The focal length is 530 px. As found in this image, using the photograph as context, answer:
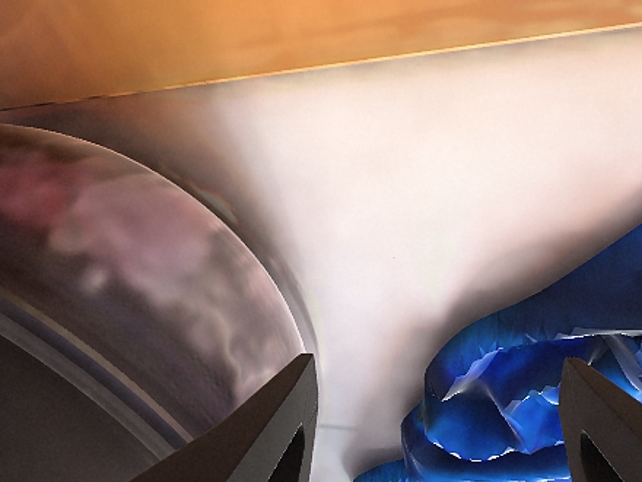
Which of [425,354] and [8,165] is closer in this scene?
[8,165]

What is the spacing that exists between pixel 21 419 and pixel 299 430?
0.309 feet

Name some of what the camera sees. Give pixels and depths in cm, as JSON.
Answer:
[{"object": "black floral pot", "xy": [32, 241], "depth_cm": 16.5}]

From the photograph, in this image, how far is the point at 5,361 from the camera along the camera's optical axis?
154 millimetres

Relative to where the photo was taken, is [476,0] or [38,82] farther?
[38,82]

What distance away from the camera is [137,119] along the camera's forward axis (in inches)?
9.40

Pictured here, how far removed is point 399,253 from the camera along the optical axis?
23.3 cm

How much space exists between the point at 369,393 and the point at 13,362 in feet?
0.603

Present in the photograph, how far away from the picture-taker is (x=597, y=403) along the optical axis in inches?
3.40

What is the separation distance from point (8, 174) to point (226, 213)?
0.093 meters

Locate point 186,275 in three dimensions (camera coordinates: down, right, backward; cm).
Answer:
(1.1, -4.5, -18.7)

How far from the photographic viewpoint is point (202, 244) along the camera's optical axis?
0.202 m

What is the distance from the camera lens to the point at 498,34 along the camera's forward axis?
0.485ft

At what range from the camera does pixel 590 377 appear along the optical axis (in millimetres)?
93

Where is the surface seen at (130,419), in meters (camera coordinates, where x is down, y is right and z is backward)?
(0.048, -0.051, -0.151)

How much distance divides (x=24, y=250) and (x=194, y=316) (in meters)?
0.053

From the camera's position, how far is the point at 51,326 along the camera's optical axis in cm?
14.5

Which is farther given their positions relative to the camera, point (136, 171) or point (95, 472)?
point (136, 171)
